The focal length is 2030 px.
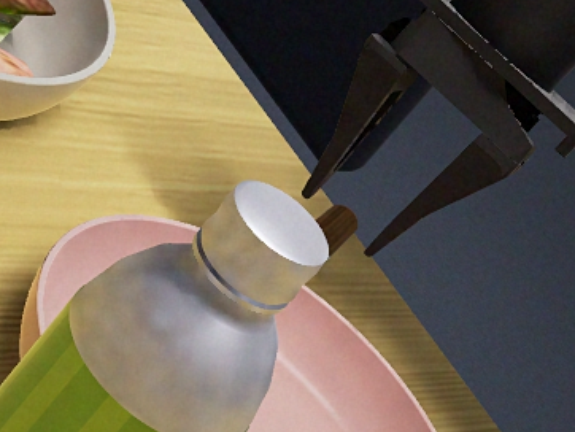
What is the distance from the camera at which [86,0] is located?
931 millimetres

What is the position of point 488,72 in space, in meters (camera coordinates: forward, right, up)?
(0.812, 0.080, 0.057)

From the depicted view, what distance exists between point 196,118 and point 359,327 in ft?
0.44

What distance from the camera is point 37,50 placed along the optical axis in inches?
36.21

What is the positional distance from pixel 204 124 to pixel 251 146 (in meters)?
0.03

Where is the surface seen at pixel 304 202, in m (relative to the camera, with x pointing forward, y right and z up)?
(0.984, 0.008, 0.007)

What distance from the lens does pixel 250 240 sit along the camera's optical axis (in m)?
0.53

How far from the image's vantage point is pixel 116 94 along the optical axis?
945 mm

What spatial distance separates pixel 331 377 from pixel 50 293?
142 millimetres

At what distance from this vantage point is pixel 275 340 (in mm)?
561

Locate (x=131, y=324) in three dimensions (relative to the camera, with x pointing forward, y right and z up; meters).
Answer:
(0.541, -0.042, -0.029)

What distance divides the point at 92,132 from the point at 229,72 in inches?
5.79

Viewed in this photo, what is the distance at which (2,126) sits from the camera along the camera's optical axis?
86.2 centimetres

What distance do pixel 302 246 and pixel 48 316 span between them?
0.25 meters

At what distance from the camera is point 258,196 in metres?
0.54

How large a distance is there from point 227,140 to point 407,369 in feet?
0.48

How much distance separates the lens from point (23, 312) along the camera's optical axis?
0.77 m

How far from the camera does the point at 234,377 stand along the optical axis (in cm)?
54.5
